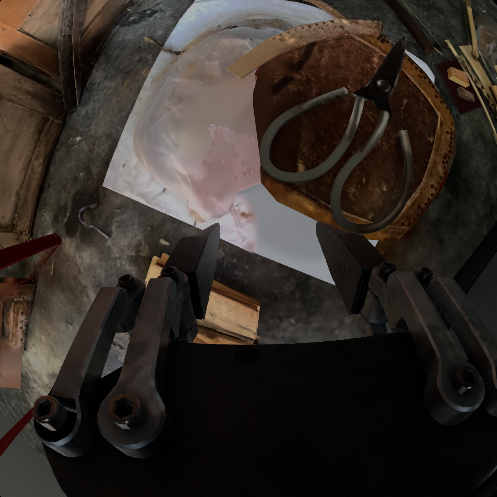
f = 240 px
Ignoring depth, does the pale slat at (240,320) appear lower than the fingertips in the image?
yes
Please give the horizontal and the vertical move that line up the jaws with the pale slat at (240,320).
left 24 millimetres, down 206 millimetres
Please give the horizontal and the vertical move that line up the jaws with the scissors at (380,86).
right 89 millimetres, up 97 millimetres
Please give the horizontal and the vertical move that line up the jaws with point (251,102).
left 9 millimetres, up 85 millimetres
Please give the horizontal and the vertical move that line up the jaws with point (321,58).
right 48 millimetres, up 119 millimetres
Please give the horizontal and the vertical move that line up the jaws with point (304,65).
right 33 millimetres, up 110 millimetres
